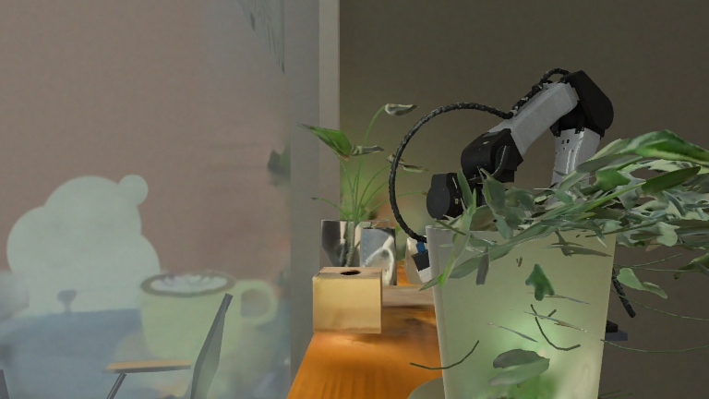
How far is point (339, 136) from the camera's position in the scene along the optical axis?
1277 millimetres

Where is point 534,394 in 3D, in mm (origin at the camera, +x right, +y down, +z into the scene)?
(132, 144, 316)

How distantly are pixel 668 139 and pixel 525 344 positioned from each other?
17.7 cm

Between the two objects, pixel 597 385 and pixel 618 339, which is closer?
pixel 597 385

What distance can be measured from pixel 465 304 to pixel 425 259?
0.345 m

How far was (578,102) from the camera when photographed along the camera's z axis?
787 mm

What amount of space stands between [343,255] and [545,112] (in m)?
0.721

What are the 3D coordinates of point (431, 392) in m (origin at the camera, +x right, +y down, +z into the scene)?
(0.079, 0.198, 0.443)

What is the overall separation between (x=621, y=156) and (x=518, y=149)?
1.641ft

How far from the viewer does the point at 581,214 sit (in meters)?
0.228

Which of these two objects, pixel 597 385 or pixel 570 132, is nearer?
pixel 597 385

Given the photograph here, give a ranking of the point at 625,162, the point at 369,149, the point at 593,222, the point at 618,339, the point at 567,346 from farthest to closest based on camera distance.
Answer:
1. the point at 369,149
2. the point at 618,339
3. the point at 567,346
4. the point at 593,222
5. the point at 625,162

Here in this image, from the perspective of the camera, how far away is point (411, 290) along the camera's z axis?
1012 mm

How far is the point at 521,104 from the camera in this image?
733 millimetres

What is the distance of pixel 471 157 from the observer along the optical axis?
0.692m

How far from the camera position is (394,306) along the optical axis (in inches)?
33.20

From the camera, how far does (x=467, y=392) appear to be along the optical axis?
34.3cm
